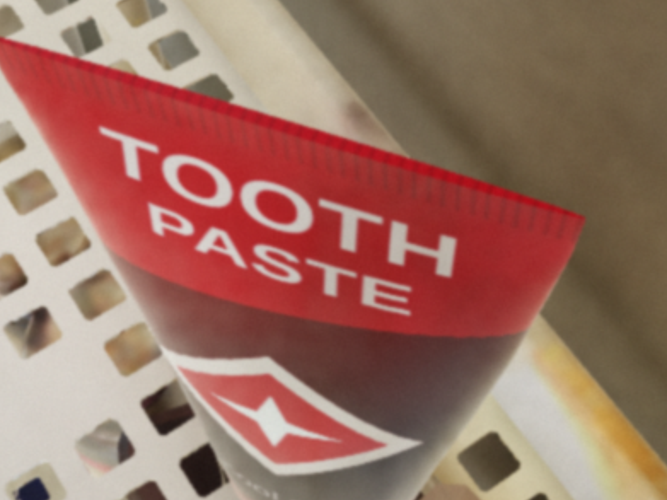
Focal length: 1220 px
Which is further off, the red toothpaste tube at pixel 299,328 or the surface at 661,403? That's the surface at 661,403.
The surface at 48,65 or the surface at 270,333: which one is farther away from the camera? The surface at 270,333 sits farther back.
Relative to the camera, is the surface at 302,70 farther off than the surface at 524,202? yes
